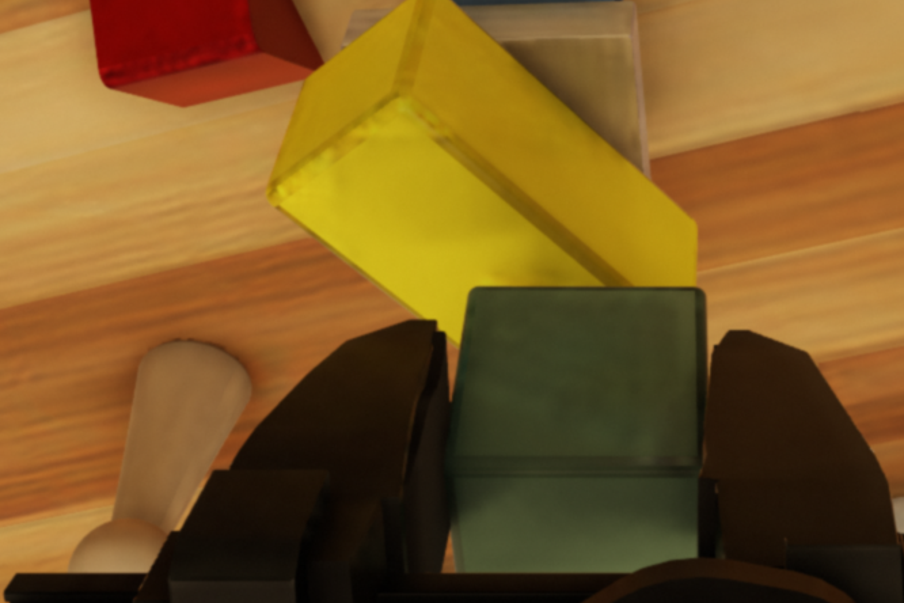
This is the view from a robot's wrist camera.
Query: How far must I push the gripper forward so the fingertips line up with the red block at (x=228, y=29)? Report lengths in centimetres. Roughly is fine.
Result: 9
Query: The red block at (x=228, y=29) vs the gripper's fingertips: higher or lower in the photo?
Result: higher
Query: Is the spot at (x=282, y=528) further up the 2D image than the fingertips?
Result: no
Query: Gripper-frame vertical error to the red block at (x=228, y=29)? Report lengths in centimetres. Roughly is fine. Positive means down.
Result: -2
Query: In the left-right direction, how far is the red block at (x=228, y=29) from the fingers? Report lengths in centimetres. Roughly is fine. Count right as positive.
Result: -6
